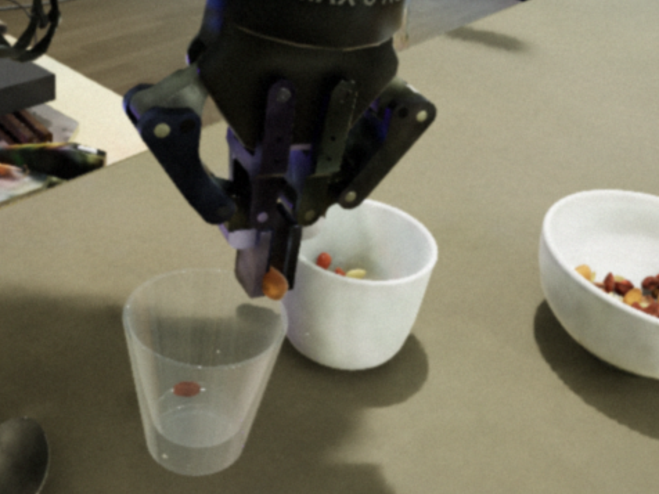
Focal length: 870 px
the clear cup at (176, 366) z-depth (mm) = 377
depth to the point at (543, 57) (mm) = 1040
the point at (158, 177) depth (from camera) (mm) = 670
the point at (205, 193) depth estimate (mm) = 344
